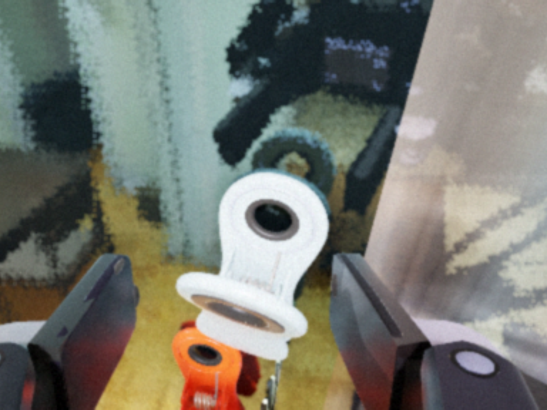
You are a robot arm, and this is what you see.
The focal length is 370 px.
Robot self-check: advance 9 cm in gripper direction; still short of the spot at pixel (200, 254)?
no
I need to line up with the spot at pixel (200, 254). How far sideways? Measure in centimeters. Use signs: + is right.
-1.3
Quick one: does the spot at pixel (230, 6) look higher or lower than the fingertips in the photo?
higher
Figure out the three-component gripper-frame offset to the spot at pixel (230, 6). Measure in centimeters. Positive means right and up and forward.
-0.1, +6.9, +0.6
